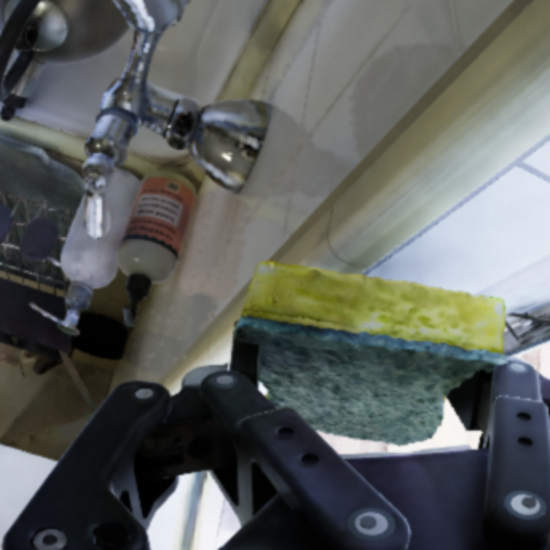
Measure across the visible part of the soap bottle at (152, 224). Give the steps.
Actual size: about 6.6 cm
Edges: (129, 217), (184, 234)
Size in the image = sqrt((184 - 129)^2 + (234 - 217)^2) = 58 px
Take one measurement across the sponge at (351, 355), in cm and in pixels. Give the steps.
Actual size: about 6.7 cm
Edges: (233, 337), (474, 374)
Size in the image = sqrt((474 - 233)^2 + (374 - 337)^2) = 244 px
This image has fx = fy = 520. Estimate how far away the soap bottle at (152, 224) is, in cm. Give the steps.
Distance from the camera = focal length * actual size / size in the image = 520 * 6.6 / 58 = 59.2 cm
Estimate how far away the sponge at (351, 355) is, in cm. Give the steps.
Distance from the camera = focal length * actual size / size in the image = 520 * 6.7 / 244 = 14.3 cm
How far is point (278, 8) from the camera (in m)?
0.387
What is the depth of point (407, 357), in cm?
13.1
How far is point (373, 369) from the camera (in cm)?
14.2
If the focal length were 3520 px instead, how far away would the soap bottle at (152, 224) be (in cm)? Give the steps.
Distance from the camera = focal length * actual size / size in the image = 3520 * 6.6 / 58 = 400.6 cm
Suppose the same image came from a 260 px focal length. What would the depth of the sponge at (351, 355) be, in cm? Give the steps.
Distance from the camera = focal length * actual size / size in the image = 260 * 6.7 / 244 = 7.1 cm
